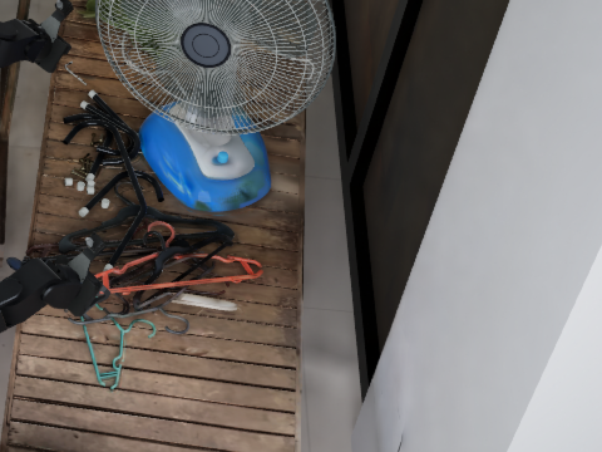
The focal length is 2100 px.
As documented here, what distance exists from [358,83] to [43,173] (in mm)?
948

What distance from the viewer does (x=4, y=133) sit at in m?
4.46

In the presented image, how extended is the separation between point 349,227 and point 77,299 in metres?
1.02

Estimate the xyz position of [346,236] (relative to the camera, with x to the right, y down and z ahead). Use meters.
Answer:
(0.099, 0.023, 4.552)

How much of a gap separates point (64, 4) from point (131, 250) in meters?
0.52

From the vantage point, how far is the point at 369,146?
449.1 cm

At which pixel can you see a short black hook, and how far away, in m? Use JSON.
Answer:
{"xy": [134, 134], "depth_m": 4.116}

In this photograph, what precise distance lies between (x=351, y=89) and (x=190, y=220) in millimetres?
888

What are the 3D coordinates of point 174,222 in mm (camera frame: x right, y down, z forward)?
(-241, -6, 4007)

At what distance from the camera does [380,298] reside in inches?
169.64

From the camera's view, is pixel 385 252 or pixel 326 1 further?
pixel 385 252

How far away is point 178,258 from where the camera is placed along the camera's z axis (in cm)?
392.7

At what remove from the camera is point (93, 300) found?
370.4 cm

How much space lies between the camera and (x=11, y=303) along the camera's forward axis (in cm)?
353.5

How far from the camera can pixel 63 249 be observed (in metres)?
3.89

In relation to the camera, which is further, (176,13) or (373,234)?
(373,234)

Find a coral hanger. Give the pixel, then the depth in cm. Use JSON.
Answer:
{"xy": [245, 265], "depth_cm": 395.9}

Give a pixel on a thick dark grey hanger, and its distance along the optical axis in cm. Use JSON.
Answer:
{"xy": [63, 244], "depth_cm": 389.6}

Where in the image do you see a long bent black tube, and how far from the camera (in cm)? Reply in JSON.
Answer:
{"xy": [114, 258], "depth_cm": 389.0}

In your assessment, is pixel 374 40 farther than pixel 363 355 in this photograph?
Yes

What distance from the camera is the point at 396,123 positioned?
431.5 cm
